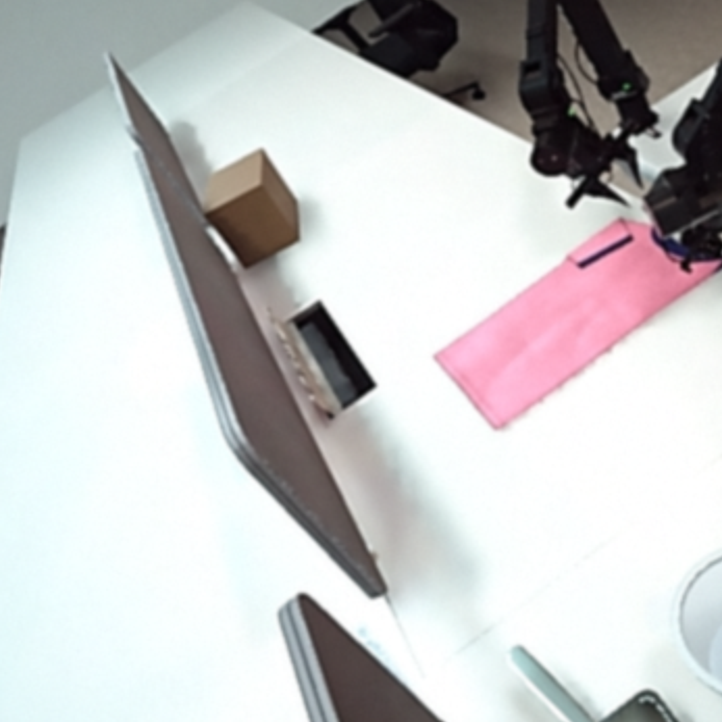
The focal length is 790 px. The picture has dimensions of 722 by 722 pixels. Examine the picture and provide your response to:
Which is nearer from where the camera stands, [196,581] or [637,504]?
[637,504]

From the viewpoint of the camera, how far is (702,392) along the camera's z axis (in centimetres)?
97.4

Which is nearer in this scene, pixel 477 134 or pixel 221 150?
pixel 477 134

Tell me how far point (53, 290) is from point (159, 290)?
0.544m

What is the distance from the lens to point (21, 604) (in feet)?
4.593

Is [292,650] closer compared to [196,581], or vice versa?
[292,650]

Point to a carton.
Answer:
[248,229]

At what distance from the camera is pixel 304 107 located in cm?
258.1

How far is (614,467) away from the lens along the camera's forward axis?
965 millimetres

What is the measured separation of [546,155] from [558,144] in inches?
0.94

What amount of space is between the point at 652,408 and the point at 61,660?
93.2cm

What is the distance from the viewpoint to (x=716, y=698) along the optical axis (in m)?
0.719

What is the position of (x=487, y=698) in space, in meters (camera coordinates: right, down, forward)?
(0.137, 0.360, 0.844)

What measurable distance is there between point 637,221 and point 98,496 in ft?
3.538

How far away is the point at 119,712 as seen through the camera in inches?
43.75

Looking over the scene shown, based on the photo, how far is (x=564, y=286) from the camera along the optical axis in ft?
4.134

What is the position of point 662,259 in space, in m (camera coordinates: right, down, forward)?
(0.468, -0.159, 1.178)

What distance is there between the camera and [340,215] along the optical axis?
1876mm
